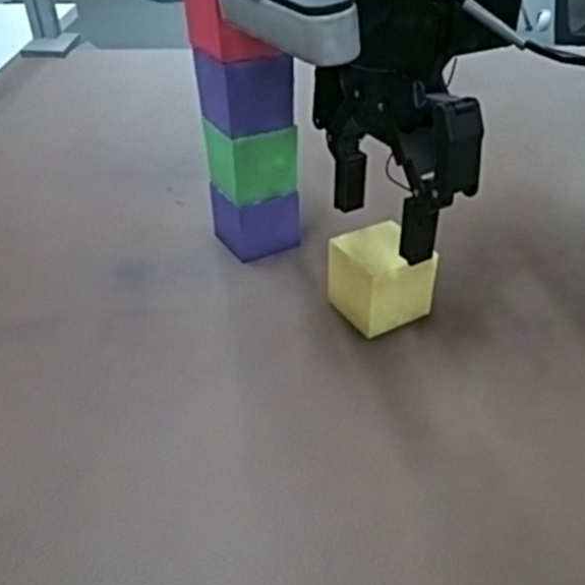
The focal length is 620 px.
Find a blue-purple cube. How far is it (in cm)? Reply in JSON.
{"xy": [239, 226], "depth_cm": 53.2}
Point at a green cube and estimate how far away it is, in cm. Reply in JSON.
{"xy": [275, 167], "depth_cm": 52.2}
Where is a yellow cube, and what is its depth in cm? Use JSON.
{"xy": [377, 297], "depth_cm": 45.5}
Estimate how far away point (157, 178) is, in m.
0.687
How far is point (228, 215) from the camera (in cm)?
54.5
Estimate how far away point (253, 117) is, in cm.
48.6
